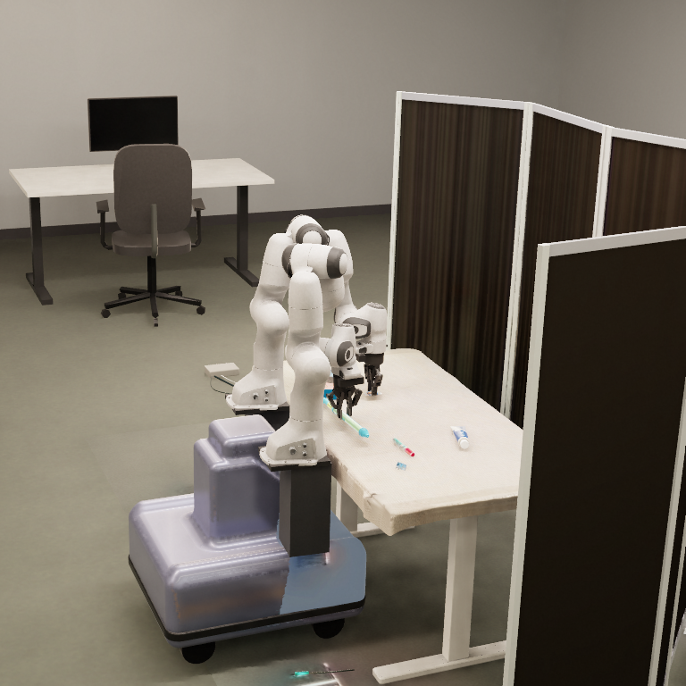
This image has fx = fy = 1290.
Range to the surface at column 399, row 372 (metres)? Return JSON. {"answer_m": 5.13}
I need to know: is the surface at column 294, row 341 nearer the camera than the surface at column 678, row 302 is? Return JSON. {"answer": false}
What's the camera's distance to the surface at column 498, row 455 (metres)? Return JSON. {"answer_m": 4.39}
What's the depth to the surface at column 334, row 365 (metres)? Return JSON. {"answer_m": 4.41}
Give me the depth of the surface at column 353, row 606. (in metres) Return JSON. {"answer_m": 4.53}
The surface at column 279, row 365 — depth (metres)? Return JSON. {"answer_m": 4.70}
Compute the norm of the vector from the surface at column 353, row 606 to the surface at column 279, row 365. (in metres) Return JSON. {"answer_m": 0.90}
